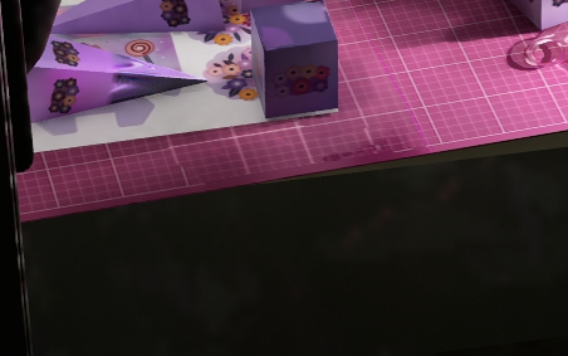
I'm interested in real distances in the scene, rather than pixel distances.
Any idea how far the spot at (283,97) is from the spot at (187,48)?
About 0.12 metres.
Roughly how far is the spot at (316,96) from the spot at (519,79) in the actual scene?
Somewhere around 0.17 metres.
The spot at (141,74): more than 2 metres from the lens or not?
Yes
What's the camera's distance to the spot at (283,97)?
2.64 metres from the camera.
